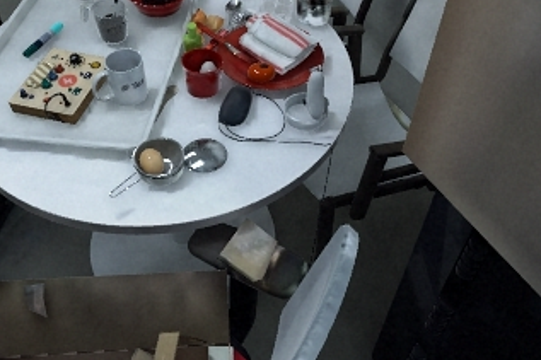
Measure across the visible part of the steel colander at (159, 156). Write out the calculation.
Actual span ≈ 9.6 cm
Edges: (138, 169), (180, 144)
Apparent span = sqrt((180 - 138)^2 + (169 - 144)^2) = 49 px
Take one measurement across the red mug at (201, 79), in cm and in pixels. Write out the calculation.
Actual span ≈ 11.6 cm
Edges: (201, 47), (201, 98)
Apparent span = 98 - 47 = 51 px
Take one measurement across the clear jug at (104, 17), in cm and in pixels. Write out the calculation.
Actual span ≈ 10.5 cm
Edges: (104, 0), (104, 42)
Apparent span = 42 - 0 = 42 px
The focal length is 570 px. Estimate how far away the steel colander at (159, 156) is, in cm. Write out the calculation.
Distance = focal length * actual span / apparent span = 570 * 9.6 / 49 = 111.7 cm
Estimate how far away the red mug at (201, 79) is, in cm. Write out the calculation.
Distance = focal length * actual span / apparent span = 570 * 11.6 / 51 = 129.6 cm
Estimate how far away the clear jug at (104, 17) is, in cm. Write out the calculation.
Distance = focal length * actual span / apparent span = 570 * 10.5 / 42 = 142.5 cm
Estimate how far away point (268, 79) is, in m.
1.295
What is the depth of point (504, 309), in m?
0.959
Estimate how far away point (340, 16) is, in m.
1.823
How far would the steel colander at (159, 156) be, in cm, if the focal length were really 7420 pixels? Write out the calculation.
Distance = focal length * actual span / apparent span = 7420 * 9.6 / 49 = 1453.7 cm
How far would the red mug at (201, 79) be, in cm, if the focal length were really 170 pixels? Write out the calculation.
Distance = focal length * actual span / apparent span = 170 * 11.6 / 51 = 38.7 cm
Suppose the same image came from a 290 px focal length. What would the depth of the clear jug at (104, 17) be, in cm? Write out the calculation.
Distance = focal length * actual span / apparent span = 290 * 10.5 / 42 = 72.5 cm
